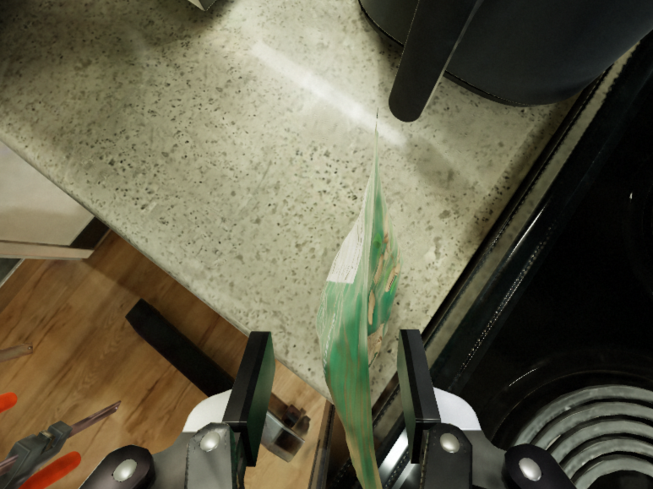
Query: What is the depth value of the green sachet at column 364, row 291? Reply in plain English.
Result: About 15 cm.
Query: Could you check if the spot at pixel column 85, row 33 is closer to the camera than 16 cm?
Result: nope
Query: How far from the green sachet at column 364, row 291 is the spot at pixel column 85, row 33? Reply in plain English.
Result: I get 43 cm.
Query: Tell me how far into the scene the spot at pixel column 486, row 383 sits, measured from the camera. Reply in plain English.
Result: Roughly 26 cm from the viewpoint.
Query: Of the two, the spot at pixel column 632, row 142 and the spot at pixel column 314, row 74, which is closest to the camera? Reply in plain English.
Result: The spot at pixel column 632, row 142, I think.
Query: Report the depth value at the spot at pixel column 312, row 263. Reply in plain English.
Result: 33 cm, roughly.
